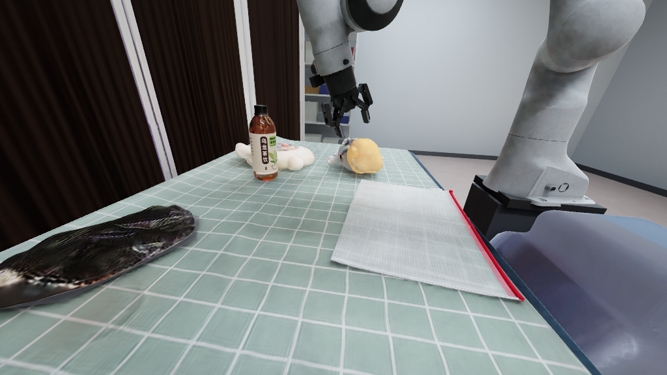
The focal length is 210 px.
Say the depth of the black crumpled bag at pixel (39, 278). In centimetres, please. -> 22.5
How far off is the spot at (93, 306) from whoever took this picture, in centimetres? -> 22.7
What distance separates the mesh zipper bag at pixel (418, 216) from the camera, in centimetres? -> 42.6
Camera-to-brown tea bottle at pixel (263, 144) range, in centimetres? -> 51.9
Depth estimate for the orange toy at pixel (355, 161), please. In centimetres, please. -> 59.5
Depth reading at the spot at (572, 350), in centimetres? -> 21.2
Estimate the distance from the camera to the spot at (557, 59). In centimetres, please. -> 40.1
